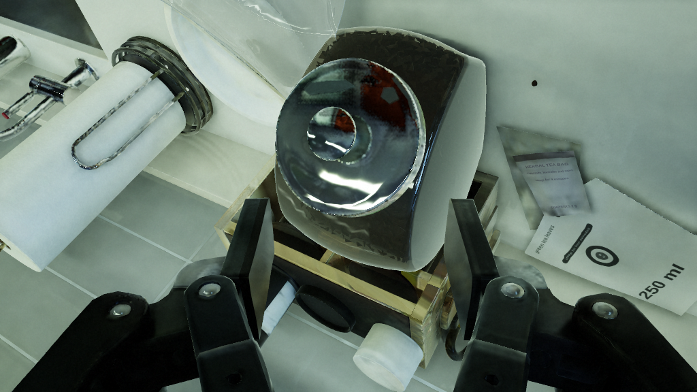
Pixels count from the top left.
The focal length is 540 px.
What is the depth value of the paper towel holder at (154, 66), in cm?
Approximately 77.3 centimetres.
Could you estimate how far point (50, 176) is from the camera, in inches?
About 26.5 inches.
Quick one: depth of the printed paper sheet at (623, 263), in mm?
That's 596 millimetres.
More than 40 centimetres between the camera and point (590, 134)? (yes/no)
yes
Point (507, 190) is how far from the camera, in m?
Roughly 0.624 metres from the viewpoint.
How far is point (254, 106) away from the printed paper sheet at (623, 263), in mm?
That's roughly 497 millimetres.
